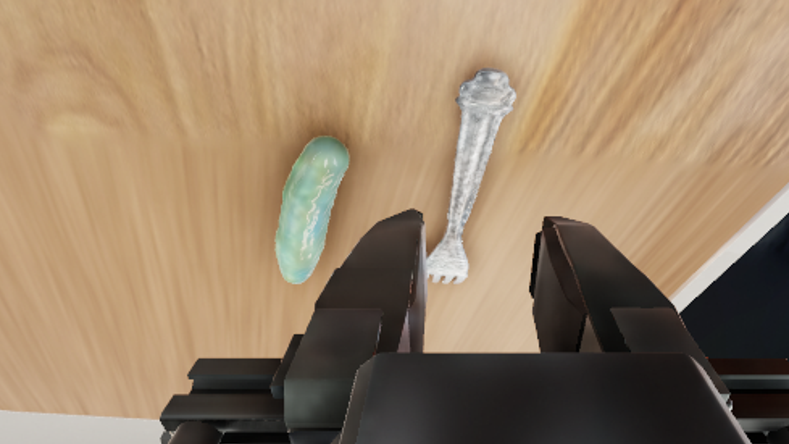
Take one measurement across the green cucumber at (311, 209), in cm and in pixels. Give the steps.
True span: about 1.8 cm
Endpoints: (282, 201), (330, 215)
Span in the image = sqrt((330 - 282)^2 + (215 - 201)^2) = 50 px
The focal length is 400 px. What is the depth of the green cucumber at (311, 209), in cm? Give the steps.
Distance = focal length * true span / span in the image = 400 * 1.8 / 50 = 14.4 cm
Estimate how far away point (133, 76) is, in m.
0.13
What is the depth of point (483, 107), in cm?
13.7
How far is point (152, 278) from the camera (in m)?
0.19
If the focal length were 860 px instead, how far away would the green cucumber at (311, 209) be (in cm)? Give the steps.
Distance = focal length * true span / span in the image = 860 * 1.8 / 50 = 31.0 cm
